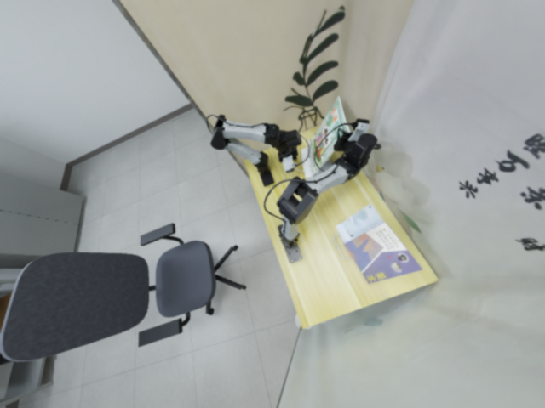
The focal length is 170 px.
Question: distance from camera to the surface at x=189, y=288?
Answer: 120.8 centimeters.

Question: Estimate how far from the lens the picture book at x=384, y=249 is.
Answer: 67.1 centimeters.

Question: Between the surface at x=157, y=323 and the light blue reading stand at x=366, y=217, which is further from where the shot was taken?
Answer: The surface at x=157, y=323.

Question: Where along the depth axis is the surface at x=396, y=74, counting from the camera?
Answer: 51.3 centimeters.

